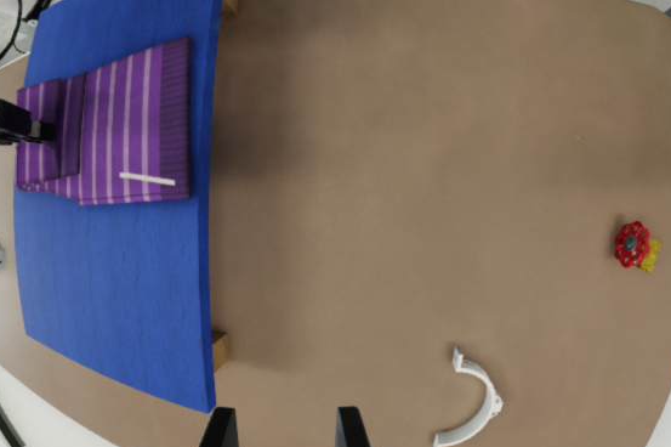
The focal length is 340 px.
> How far forward must the end effector still travel before its fingertips draw even with the white curved pipe clamp at <477, 422>?
A: 223 mm
B: 108 mm
A
> From the jaws, how far left or right is the board at <119, 255>?
A: left by 189 mm
B: right by 189 mm
A
> gripper to the white curved pipe clamp at <477, 422>: go left or go right?
A: left
B: right
B
